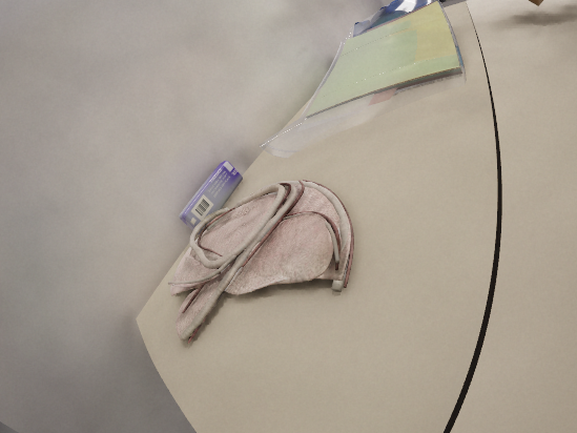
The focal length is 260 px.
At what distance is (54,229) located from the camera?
269mm

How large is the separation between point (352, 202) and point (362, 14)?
1.03m

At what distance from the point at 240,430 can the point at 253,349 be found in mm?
60

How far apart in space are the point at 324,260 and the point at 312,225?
0.04 m

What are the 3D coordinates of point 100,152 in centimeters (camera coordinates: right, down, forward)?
(-28.3, -9.7, 31.5)

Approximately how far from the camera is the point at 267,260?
210mm

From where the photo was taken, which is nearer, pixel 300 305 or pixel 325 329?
pixel 325 329

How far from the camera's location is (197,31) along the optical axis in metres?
0.40

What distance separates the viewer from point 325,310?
0.16 metres

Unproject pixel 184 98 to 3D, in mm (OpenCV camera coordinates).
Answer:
(-182, -207, 401)

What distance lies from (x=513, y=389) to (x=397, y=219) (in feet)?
0.42

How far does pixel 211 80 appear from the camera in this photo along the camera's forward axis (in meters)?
0.43

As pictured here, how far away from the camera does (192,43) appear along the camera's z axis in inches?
15.81

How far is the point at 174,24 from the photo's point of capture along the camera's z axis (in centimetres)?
37.3

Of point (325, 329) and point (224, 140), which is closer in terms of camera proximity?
point (325, 329)

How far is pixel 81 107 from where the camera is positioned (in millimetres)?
288

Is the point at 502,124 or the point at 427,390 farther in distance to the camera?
the point at 502,124
